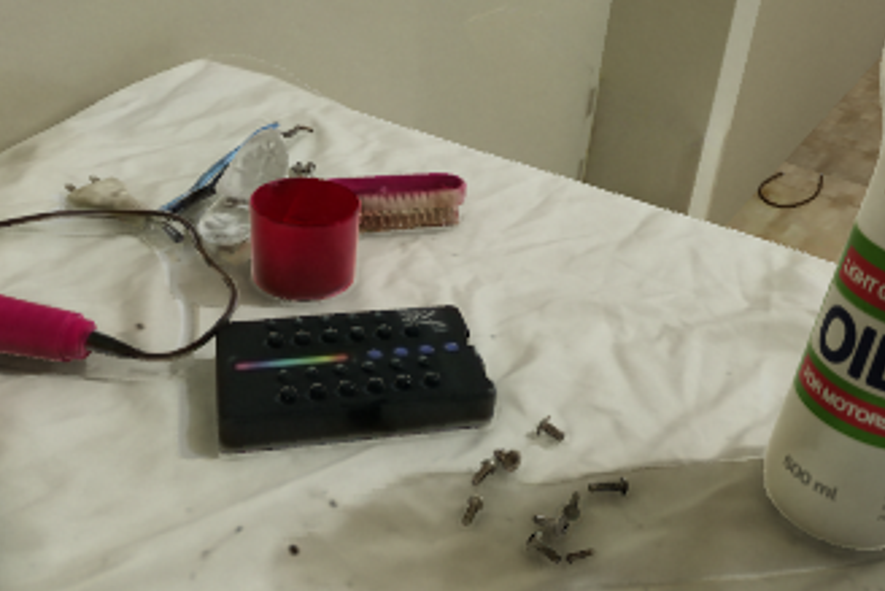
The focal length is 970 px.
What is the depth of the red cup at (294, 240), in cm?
48.0
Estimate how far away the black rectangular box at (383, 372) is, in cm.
41.2
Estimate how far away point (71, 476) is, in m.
0.372
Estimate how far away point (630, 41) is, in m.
1.451
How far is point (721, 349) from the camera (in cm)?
49.6
